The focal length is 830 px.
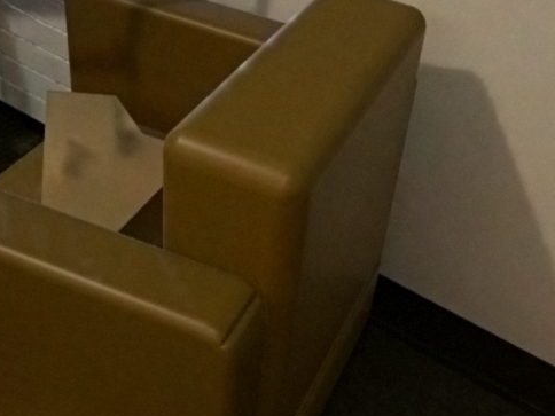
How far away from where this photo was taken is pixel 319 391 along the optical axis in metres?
1.469

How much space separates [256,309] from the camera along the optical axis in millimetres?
1020

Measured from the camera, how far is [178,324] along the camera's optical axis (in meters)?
0.980

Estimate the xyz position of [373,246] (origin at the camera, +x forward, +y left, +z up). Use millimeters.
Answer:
(1511, -175, -71)

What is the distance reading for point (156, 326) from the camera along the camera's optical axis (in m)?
0.994

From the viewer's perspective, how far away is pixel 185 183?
0.994 m

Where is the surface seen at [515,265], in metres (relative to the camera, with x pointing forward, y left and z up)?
(1.604, -0.468, -0.114)

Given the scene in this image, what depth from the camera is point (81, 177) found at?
136.5 cm

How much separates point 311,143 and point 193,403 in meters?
0.353

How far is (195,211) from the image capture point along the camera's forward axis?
3.325 ft

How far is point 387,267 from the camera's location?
5.989 ft

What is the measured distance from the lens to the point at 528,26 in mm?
1342

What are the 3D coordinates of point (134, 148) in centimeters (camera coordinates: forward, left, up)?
(143.4, 23.8, 10.2)
